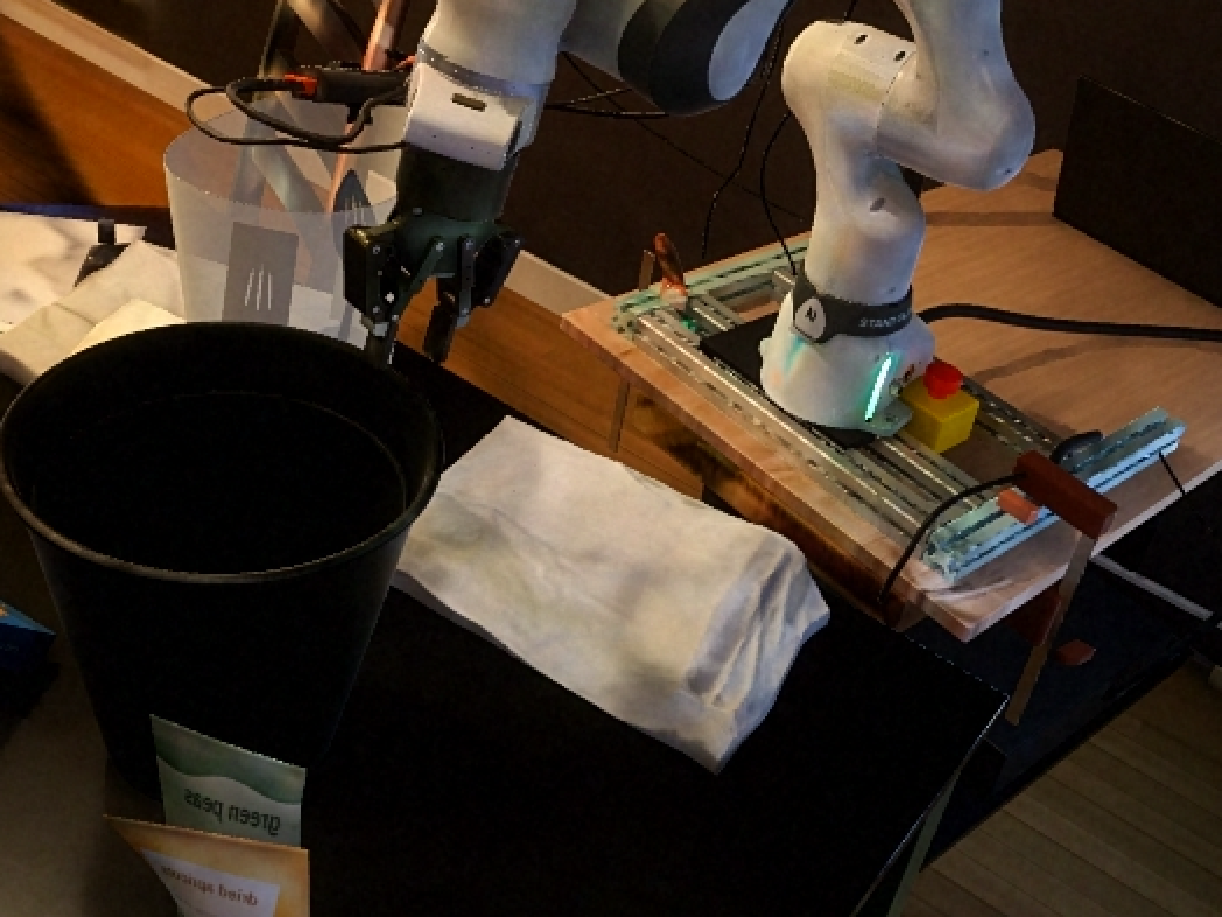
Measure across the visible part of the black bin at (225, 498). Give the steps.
Actual size: about 31.8 cm
Edges: (165, 324), (334, 734)
Apparent size = sqrt((334 - 165)^2 + (734 - 324)^2) = 443 px
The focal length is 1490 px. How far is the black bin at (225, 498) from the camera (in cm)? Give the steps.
Depth = focal length * actual size / apparent size = 1490 * 31.8 / 443 = 107.0 cm
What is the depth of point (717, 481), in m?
1.583
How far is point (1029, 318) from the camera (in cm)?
177.9
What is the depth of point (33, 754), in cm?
107.4
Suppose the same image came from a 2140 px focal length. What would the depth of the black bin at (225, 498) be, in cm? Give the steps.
Depth = focal length * actual size / apparent size = 2140 * 31.8 / 443 = 153.6 cm
